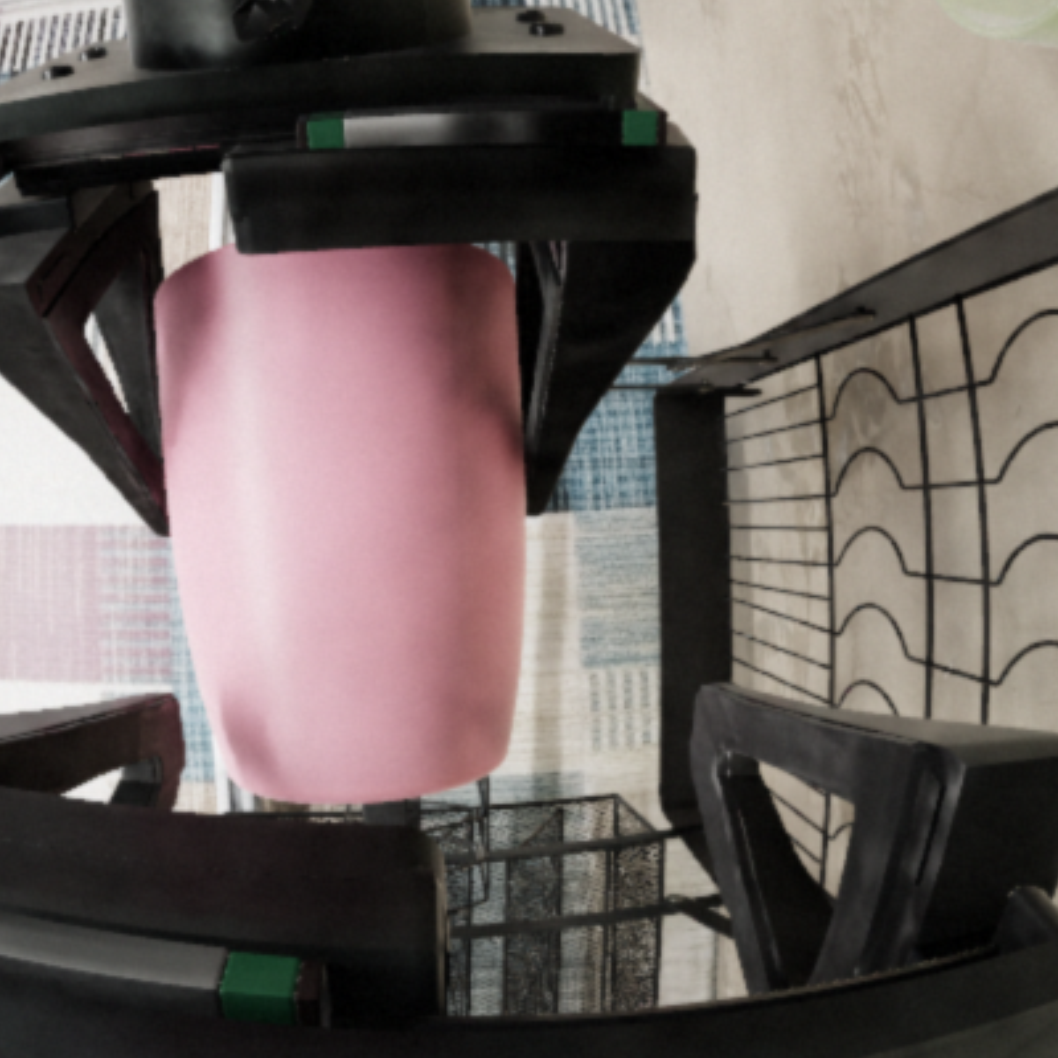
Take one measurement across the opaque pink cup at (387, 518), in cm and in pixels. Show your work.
Real size ~ 6.8 cm
Endpoints: (169, 530), (526, 511)
Size in the image = sqrt((526 - 169)**2 + (530 - 511)**2) = 358 px
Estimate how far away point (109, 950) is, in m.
0.048
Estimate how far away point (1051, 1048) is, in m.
0.039
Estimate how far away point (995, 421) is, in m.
0.284
